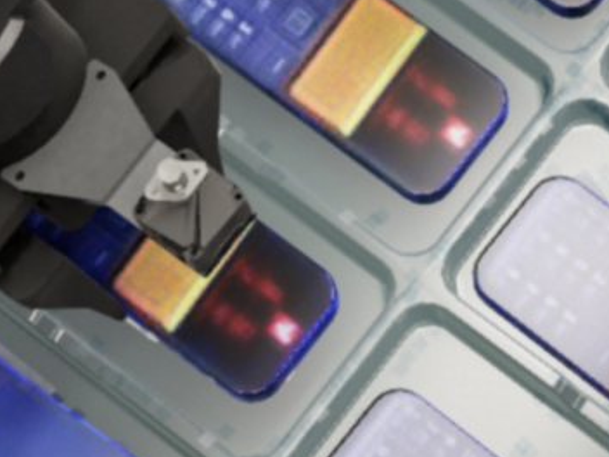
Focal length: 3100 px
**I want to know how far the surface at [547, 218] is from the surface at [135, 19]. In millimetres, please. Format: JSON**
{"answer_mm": 175}

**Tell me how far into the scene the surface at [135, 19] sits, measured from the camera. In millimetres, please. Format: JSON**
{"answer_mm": 965}

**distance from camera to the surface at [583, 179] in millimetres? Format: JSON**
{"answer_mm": 1073}

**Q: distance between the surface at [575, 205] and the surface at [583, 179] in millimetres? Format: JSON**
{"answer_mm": 19}

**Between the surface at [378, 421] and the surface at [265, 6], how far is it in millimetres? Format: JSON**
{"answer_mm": 153}

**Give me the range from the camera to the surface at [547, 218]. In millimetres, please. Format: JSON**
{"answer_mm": 1056}

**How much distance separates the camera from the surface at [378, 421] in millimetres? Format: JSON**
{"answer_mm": 1045}

